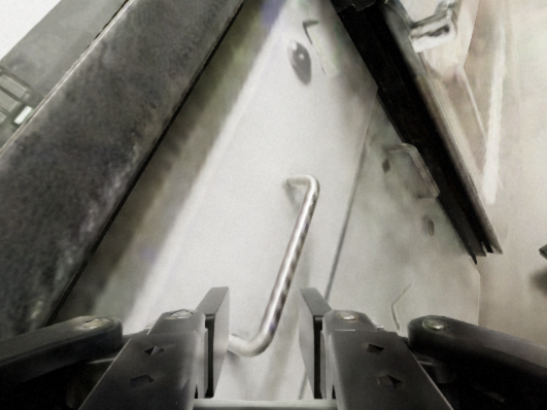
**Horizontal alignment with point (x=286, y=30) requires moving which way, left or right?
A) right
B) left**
A

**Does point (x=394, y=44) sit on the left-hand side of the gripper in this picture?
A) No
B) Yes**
A

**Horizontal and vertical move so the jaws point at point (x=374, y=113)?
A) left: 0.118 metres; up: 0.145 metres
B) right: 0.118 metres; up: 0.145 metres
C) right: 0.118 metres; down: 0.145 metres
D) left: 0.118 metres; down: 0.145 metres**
B

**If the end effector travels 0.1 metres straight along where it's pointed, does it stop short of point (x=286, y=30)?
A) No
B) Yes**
A

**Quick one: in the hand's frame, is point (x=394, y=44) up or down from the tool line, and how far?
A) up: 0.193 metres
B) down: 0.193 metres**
A

